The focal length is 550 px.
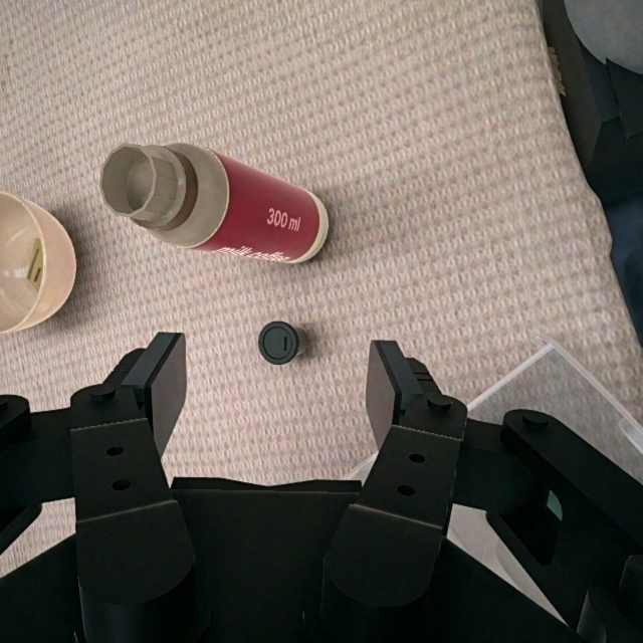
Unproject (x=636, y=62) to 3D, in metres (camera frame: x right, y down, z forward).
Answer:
(0.174, -0.143, 0.302)

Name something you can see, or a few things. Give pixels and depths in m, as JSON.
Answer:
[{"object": "coffee bottle", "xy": [155, 190], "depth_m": 0.237}, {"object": "tiny toy cup", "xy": [277, 337], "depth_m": 0.374}]

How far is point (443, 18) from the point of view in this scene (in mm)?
356

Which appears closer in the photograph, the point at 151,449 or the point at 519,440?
the point at 151,449

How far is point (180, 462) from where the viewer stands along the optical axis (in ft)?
1.465

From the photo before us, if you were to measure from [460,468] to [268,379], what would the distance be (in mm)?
309

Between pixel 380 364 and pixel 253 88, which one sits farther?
pixel 253 88

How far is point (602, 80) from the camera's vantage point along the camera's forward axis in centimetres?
32.3

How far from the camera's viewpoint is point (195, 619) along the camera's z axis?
6.2cm

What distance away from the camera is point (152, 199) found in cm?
23.8

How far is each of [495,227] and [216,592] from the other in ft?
1.050

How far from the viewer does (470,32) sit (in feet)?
1.145

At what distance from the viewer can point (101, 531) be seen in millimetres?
63

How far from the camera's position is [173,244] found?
0.904 feet

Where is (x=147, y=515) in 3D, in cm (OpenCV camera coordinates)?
(-2.1, 2.4, 6.6)

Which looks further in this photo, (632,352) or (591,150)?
(591,150)

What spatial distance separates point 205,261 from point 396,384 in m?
0.331

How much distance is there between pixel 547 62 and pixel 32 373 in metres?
0.492
